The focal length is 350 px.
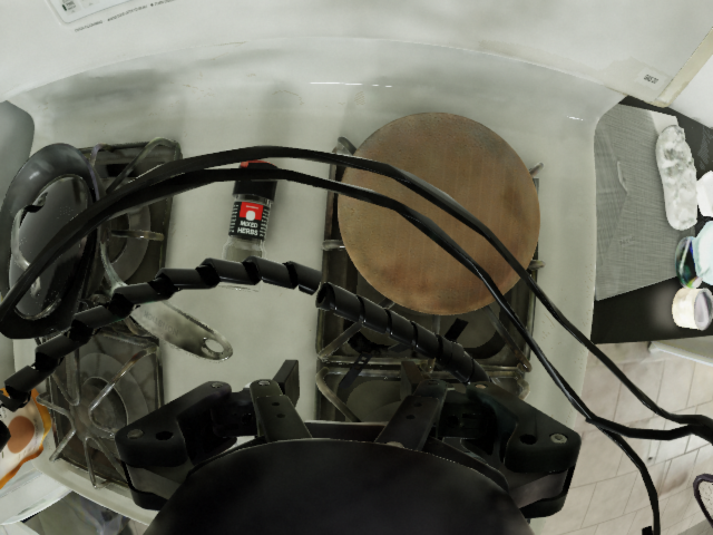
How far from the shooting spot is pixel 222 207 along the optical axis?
0.33 meters

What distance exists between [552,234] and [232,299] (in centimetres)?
33.7

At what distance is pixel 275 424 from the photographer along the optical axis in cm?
9.0

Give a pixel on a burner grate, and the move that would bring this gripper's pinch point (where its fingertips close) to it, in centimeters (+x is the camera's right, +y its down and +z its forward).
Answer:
[511, 343], offset (14.3, 1.0, 10.7)

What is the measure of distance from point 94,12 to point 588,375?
170.3cm

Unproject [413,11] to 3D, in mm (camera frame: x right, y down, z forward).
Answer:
(36, -161, 177)

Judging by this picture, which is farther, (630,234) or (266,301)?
(630,234)

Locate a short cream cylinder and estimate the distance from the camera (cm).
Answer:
[691, 315], 42.8 cm

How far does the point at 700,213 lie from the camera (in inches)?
19.11

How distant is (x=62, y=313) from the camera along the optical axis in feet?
0.81

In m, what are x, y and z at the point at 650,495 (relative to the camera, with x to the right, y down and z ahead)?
(0.135, 0.105, 0.094)

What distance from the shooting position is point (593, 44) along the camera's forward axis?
0.548 ft

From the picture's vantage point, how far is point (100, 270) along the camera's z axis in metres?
0.27

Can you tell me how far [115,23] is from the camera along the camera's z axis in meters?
0.17

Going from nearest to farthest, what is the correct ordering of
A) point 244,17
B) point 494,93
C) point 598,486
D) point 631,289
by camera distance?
point 244,17
point 494,93
point 631,289
point 598,486

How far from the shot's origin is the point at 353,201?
284 millimetres

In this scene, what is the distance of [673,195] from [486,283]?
665 millimetres

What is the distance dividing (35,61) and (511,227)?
1.529 feet

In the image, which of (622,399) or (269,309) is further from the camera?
(622,399)
